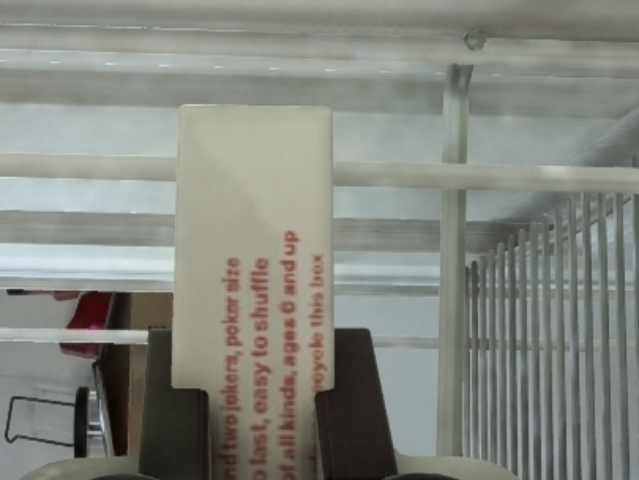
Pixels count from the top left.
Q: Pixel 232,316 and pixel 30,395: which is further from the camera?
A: Pixel 30,395
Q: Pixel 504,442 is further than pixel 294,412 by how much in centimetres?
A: 32.6 centimetres
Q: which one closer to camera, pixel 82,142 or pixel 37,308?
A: Pixel 82,142
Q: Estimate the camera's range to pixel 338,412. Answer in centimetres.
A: 14.3 centimetres
